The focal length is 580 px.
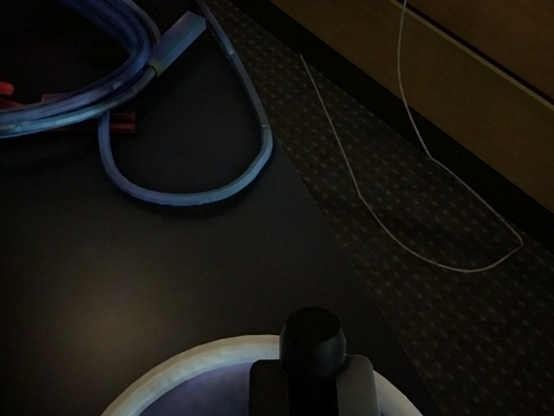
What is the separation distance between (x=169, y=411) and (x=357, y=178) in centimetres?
100.8

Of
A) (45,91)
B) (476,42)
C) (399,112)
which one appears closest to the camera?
(45,91)

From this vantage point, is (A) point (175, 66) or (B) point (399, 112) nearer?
(A) point (175, 66)

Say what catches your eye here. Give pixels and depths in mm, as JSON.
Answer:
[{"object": "cable hank", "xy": [117, 177], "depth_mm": 276}]

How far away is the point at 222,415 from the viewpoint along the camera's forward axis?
0.160m

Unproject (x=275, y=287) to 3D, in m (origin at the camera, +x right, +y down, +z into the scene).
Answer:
(-0.001, 0.036, 0.258)

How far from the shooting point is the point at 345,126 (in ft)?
3.909

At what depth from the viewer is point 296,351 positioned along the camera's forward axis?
90 millimetres

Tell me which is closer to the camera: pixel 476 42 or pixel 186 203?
pixel 186 203

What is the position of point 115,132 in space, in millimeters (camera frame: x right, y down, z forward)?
(-84, -39, 300)

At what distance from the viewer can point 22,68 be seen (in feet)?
1.071

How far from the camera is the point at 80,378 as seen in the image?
23.9 centimetres

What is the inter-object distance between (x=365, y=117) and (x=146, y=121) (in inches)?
37.07

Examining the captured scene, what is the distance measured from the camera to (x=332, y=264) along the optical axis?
26.3cm

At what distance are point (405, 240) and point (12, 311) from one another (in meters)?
0.877

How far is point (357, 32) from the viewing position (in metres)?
1.078

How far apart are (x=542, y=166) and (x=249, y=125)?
761 millimetres

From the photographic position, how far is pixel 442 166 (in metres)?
1.087
